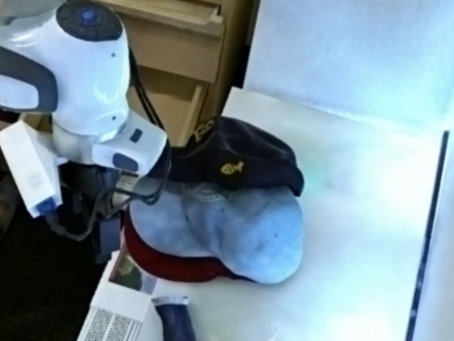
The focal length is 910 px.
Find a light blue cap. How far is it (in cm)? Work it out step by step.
Pixel: (269, 220)
Opposite edges: (133, 225), (302, 236)
Span in pixels = √((302 − 133)² + (236 − 225)²) = 169 px
Real span ≈ 24.3 cm
Depth = focal length × real span ÷ span in pixels = 910 × 24.3 ÷ 169 = 130.8 cm
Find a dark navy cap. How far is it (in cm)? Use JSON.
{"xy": [238, 151], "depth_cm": 130.3}
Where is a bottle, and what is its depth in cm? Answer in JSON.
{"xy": [3, 196], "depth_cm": 221.7}
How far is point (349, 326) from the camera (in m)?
1.282
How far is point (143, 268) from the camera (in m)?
1.308
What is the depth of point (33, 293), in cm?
215.4
